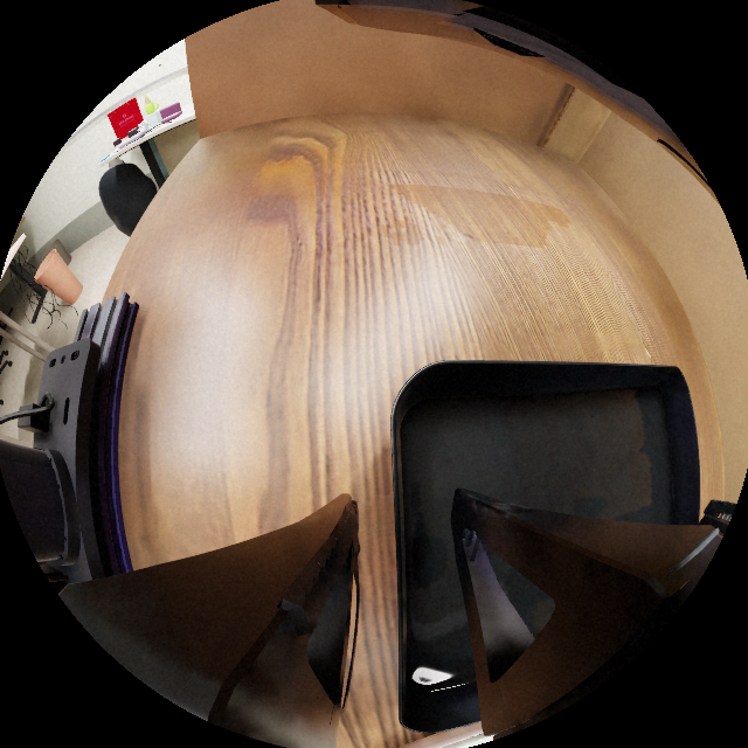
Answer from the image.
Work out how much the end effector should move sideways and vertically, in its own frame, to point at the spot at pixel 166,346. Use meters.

Left by 0.145 meters and up by 0.055 meters

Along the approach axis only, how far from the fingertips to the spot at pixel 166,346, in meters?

Approximately 0.063 meters

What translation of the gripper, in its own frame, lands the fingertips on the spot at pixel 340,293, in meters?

Left by 0.031 meters, up by 0.083 meters and forward by 0.087 meters

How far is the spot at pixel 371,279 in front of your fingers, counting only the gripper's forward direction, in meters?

Approximately 0.093 meters

